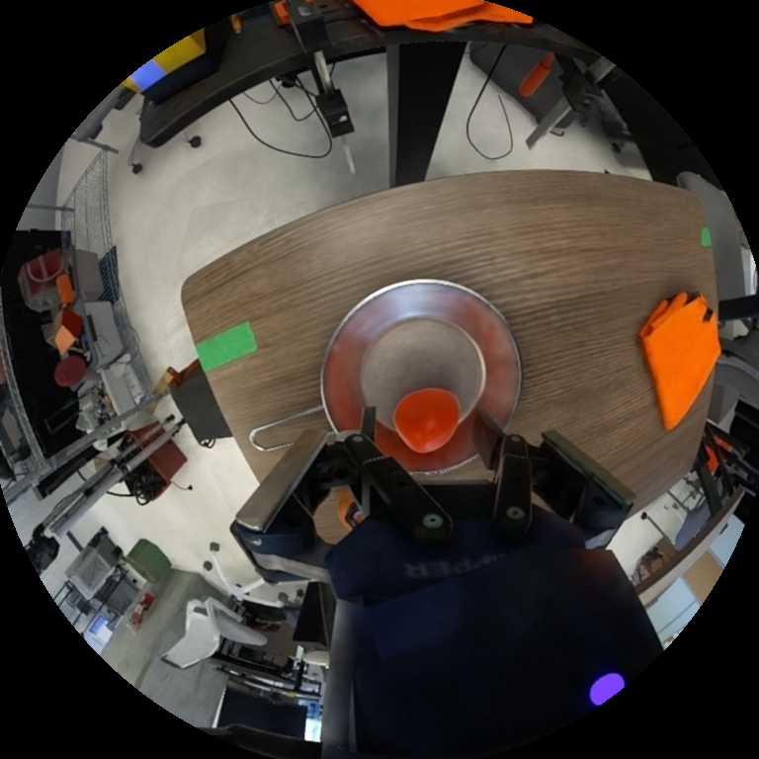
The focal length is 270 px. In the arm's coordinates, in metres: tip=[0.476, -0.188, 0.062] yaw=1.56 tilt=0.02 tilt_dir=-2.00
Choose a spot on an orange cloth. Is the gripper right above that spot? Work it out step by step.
Orange cloth: pixel (678, 369)
Where the gripper would land: (419, 401)
Offset right in the picture ≈ 0.297 m
Offset up in the picture ≈ 0.047 m
Picture right, in the arm's axes = (cos(yaw), sin(yaw)) = (cos(1.56), sin(1.56)) = (0.011, 1.000)
Picture up, in the arm's axes = (-sin(yaw), cos(yaw)) = (-1.000, 0.011)
Move = offset right × picture right + offset up × picture up = 0.297 × (0.011, 1.000) + 0.047 × (-1.000, 0.011) = (-0.044, 0.298) m
Goal = tip + move = (0.476, -0.188) + (-0.044, 0.298) = (0.432, 0.110) m
Distance to move = √((-0.044)² + 0.298²) = 0.301 m
Lined up (within 0.02 m)? 0.301 ≥ 0.02, so no
